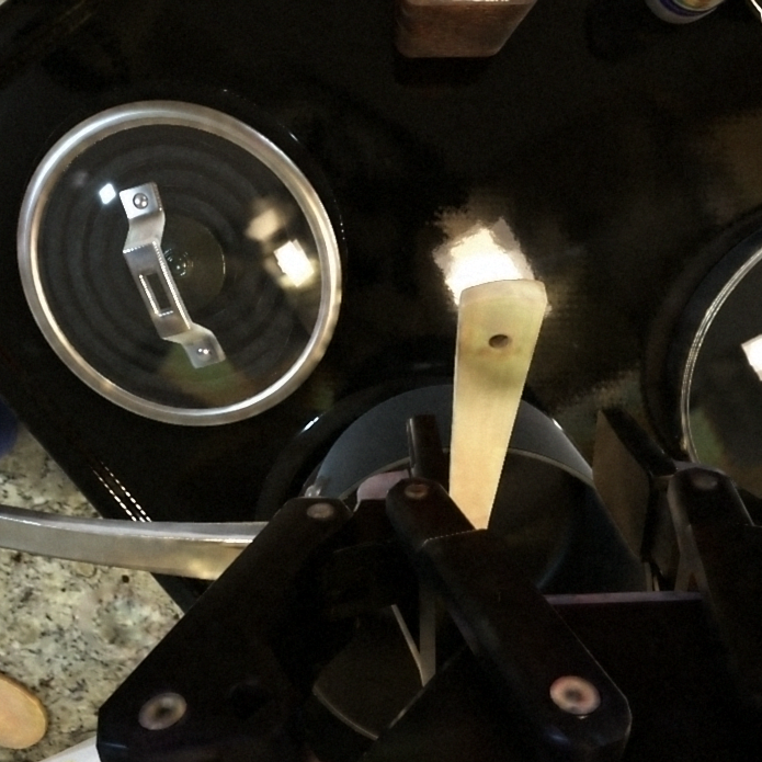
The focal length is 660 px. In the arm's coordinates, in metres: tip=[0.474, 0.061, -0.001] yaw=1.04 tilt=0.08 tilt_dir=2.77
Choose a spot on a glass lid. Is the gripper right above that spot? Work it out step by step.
Glass lid: pixel (167, 310)
Spot straight below the gripper: (481, 384)
Offset right in the picture ≈ -0.146 m
Offset up in the picture ≈ 0.011 m
Picture right, in the arm's axes = (cos(yaw), sin(yaw)) = (cos(1.04), sin(1.04)) = (0.506, 0.862)
Picture up, in the arm's axes = (-sin(yaw), cos(yaw)) = (-0.862, 0.506)
Move = offset right × picture right + offset up × picture up = -0.146 × (0.506, 0.862) + 0.011 × (-0.862, 0.506) = (-0.083, -0.120) m
New position = tip + move = (0.474, 0.061) + (-0.083, -0.120) = (0.391, -0.059) m
Distance to move = √((-0.083)² + (-0.120)²) = 0.146 m
Lined up (within 0.02 m)? 0.146 ≥ 0.02, so no
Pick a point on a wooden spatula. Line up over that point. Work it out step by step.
Wooden spatula: pixel (499, 351)
Spot straight below the gripper: (481, 384)
Offset right in the picture ≈ 0.004 m
Offset up in the picture ≈ 0.014 m
Picture right, in the arm's axes = (cos(yaw), sin(yaw)) = (cos(1.04), sin(1.04)) = (0.506, 0.862)
Picture up, in the arm's axes = (-sin(yaw), cos(yaw)) = (-0.862, 0.506)
Move = offset right × picture right + offset up × picture up = 0.004 × (0.506, 0.862) + 0.014 × (-0.862, 0.506) = (-0.010, 0.011) m
New position = tip + move = (0.474, 0.061) + (-0.010, 0.011) = (0.464, 0.072) m
Distance to move = √((-0.010)² + 0.011²) = 0.015 m
Already lined up (within 0.02 m)? 0.015 < 0.02, so yes
